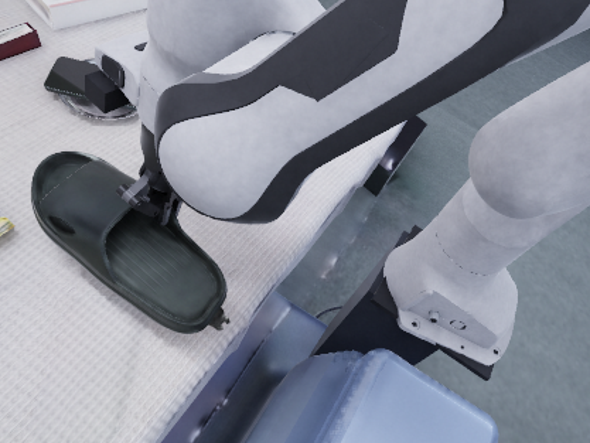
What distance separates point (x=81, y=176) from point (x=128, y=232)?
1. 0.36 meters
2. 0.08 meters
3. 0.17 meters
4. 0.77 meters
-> 2. 0.08 meters
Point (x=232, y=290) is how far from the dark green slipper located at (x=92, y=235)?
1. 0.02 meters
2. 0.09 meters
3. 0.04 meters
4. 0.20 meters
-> 4. 0.20 meters
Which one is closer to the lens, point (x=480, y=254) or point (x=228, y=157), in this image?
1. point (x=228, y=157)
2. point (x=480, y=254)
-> 1. point (x=228, y=157)
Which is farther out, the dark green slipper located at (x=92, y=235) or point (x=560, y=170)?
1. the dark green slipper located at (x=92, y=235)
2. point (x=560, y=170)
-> 1. the dark green slipper located at (x=92, y=235)
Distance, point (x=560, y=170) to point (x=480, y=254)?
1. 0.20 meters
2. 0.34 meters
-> 1. 0.20 meters
